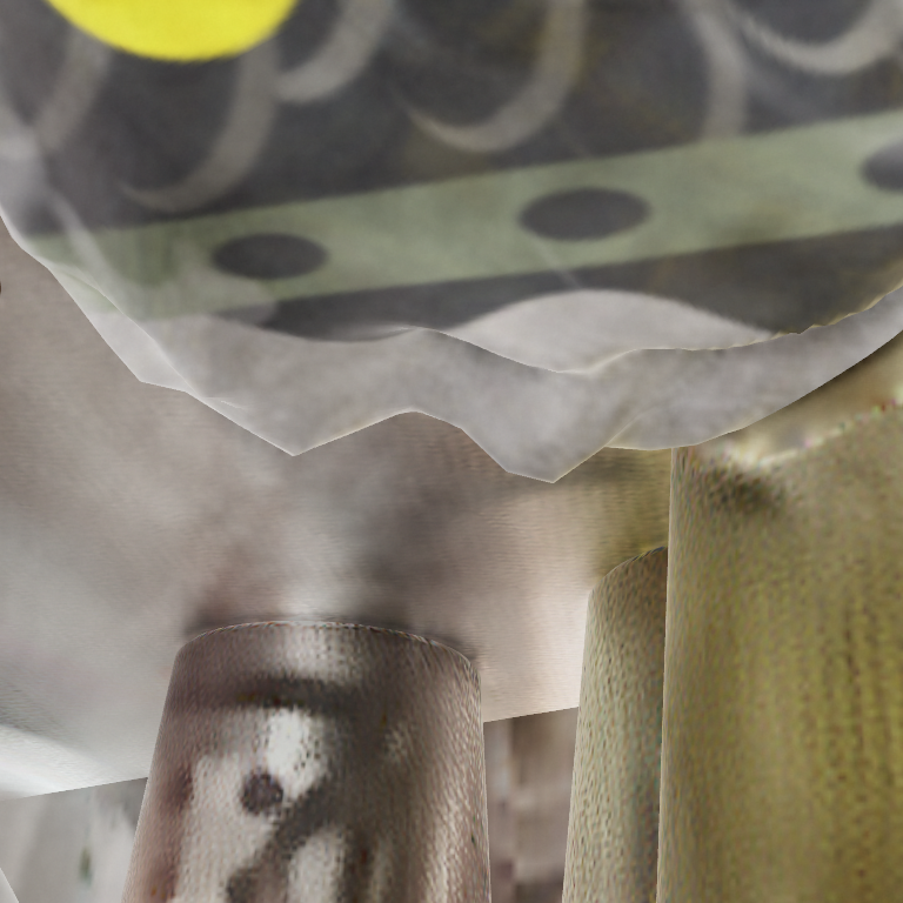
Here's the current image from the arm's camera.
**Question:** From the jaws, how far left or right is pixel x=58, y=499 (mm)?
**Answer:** Left 82mm

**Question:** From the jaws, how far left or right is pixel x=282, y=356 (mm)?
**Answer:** Left 24mm

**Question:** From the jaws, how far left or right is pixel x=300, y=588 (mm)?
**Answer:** Left 48mm

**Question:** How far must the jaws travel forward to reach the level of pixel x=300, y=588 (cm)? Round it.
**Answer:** Roughly 12cm

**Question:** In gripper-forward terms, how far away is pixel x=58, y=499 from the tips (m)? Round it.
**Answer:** Roughly 0.09m

